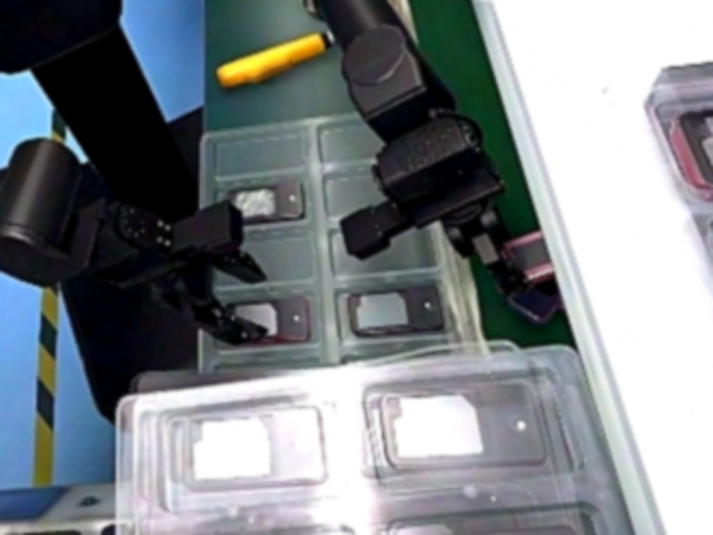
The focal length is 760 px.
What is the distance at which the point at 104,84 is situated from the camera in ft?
3.528

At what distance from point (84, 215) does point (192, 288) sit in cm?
14.4

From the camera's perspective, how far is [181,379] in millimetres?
676

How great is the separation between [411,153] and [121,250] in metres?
0.303

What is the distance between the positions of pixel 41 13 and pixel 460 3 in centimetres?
72.8

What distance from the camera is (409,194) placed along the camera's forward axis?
30.09 inches

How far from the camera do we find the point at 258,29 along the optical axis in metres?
1.220

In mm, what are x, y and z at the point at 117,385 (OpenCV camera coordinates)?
(-457, 225, 1444)

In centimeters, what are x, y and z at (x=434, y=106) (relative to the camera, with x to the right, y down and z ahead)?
(7.2, -15.4, 73.4)

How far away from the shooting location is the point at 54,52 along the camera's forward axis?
0.794 metres

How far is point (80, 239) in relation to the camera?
0.730m

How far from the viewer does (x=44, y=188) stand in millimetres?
675

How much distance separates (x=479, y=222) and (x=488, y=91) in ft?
1.326

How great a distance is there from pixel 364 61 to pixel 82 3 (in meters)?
0.312

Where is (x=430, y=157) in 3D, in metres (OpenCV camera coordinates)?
(0.066, -0.105, 0.732)

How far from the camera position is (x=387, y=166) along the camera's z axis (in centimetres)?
75.0

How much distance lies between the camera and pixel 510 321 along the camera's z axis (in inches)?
39.77
